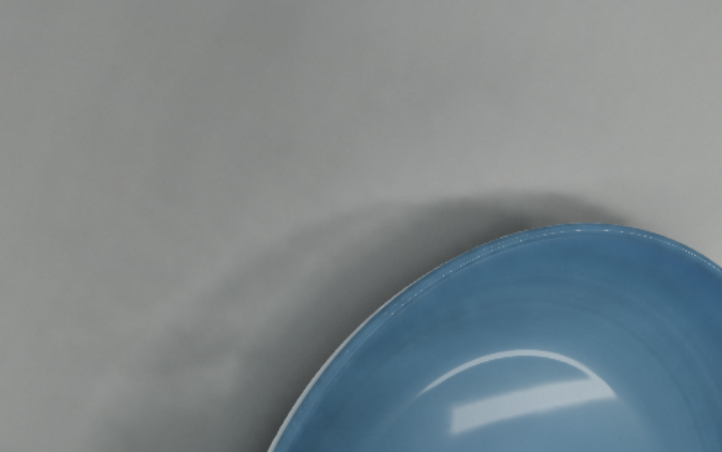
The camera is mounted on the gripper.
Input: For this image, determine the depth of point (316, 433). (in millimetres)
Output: 209 millimetres
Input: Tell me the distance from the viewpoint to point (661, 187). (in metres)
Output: 0.276 metres
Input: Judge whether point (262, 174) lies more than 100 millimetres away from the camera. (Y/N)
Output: Y
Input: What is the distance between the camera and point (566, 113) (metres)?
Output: 0.256 metres
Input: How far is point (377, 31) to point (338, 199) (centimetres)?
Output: 4.5 centimetres
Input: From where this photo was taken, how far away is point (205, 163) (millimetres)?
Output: 200 millimetres
